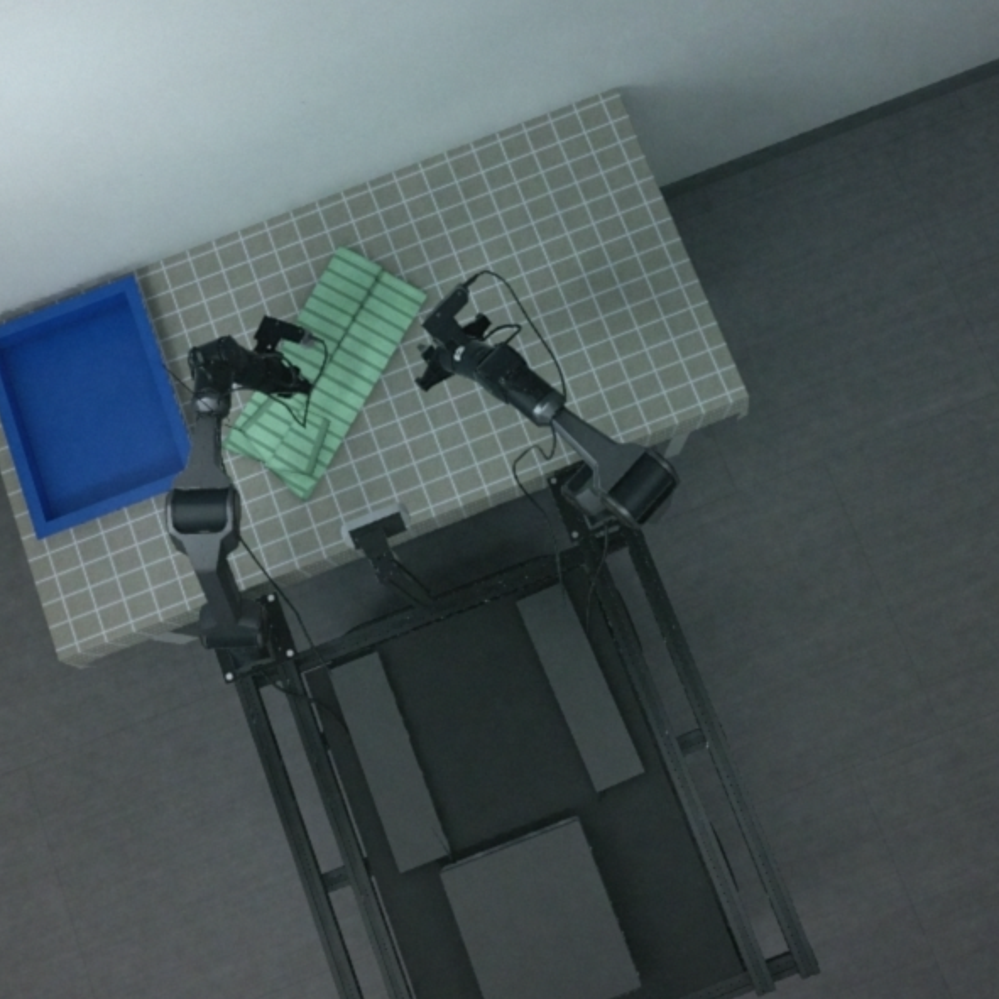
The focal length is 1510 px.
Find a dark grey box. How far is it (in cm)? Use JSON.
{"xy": [553, 881], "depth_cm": 229.4}
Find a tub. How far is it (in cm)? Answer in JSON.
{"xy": [120, 418], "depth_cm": 253.8}
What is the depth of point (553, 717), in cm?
241.2
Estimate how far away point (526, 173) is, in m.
2.588
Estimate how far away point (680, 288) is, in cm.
252.8
